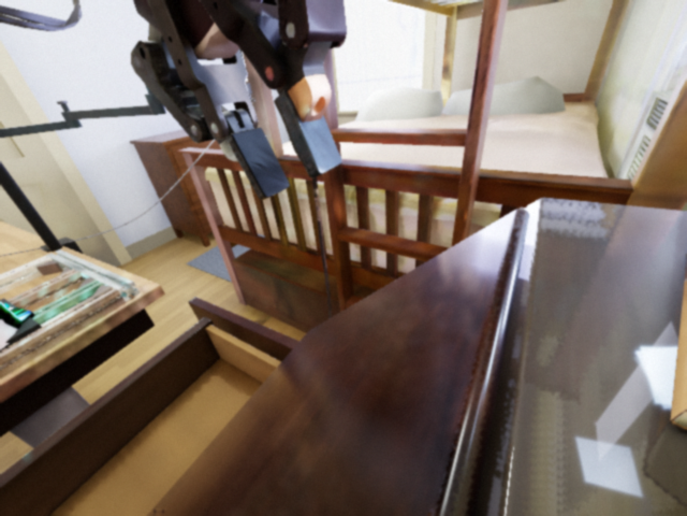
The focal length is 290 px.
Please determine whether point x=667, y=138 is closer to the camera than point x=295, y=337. yes
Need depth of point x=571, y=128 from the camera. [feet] 4.5 ft
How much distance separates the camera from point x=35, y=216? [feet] 3.0 ft
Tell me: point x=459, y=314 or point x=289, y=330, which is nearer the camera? point x=459, y=314
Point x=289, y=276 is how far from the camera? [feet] 4.6 ft
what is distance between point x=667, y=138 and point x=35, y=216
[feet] 5.1 ft
